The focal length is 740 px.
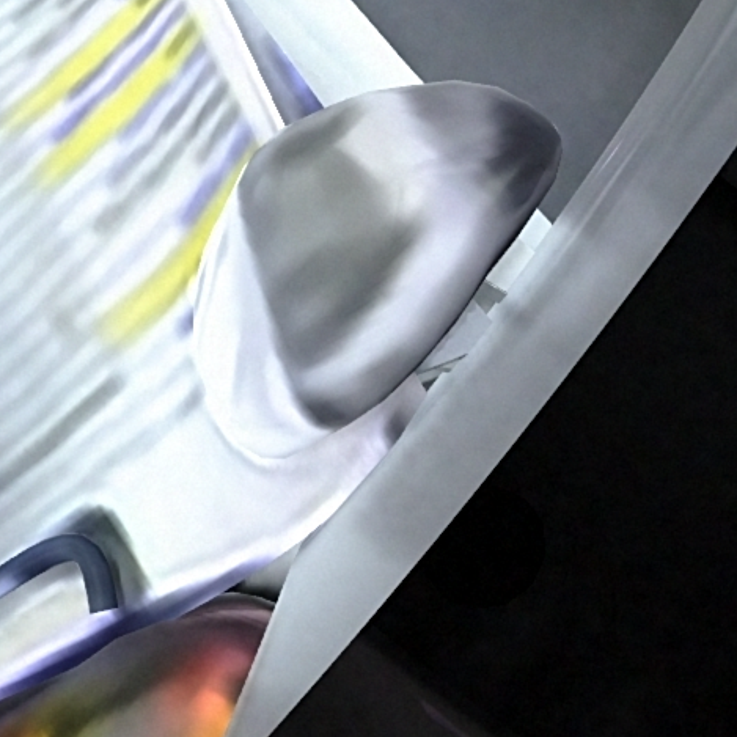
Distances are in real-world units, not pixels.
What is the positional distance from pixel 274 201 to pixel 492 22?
10.9cm

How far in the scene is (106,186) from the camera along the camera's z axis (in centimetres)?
10.9

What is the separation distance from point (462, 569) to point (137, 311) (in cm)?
6.4

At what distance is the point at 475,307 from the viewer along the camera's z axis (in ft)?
0.257

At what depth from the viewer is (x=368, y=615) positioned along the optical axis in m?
0.018

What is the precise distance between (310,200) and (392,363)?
16 millimetres

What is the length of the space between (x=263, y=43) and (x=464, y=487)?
0.307ft

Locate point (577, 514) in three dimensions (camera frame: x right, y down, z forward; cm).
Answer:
(3.4, 2.4, 11.7)

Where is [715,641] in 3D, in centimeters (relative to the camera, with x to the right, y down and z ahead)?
(6.0, 4.9, 11.5)

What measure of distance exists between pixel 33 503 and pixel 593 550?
3.52 inches

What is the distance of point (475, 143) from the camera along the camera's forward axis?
57mm

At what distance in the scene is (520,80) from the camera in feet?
0.487

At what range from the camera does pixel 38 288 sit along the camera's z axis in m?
0.111

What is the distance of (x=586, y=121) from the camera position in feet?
0.485

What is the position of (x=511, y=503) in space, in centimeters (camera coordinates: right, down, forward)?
(2.3, 2.2, 11.6)

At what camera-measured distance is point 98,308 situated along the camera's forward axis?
0.358ft

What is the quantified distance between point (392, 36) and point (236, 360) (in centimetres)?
9.7

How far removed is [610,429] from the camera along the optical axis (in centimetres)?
11.9

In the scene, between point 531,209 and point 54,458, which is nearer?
point 531,209
